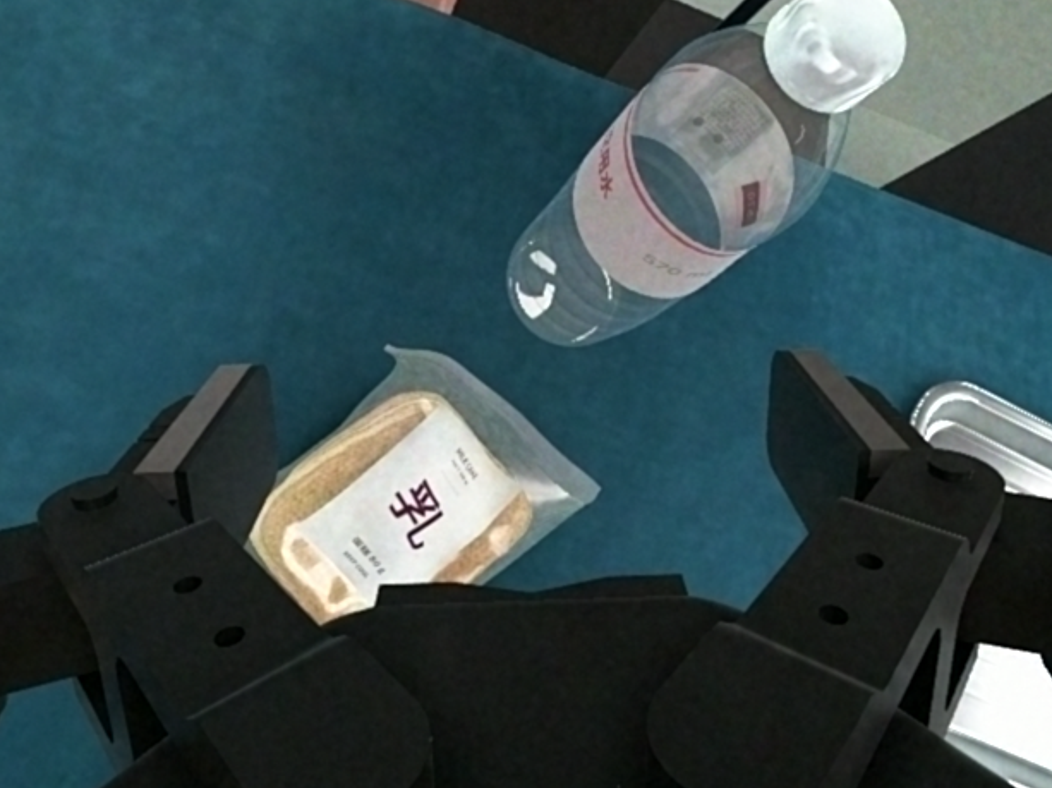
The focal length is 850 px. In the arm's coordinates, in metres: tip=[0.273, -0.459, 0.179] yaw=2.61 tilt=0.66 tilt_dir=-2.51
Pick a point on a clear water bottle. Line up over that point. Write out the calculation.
Clear water bottle: pixel (721, 182)
Going straight down, the gripper lands at: (375, 470)
Gap right in the picture ≈ 0.080 m
Gap up in the picture ≈ 0.071 m
Picture right, in the arm's axes = (cos(yaw), sin(yaw)) = (cos(2.61), sin(2.61)) = (-0.862, 0.507)
Picture up, in the arm's axes = (-sin(yaw), cos(yaw)) = (-0.507, -0.862)
Move = gap right · picture right + gap up · picture up = 0.080 · (-0.862, 0.507) + 0.071 · (-0.507, -0.862) = (-0.105, -0.021) m
Goal = tip + move = (0.273, -0.459) + (-0.105, -0.021) = (0.168, -0.480) m
Length of the move = √((-0.105)² + (-0.021)²) = 0.107 m
Lined up before moving (within 0.02 m)? 0.107 ≥ 0.02, so no
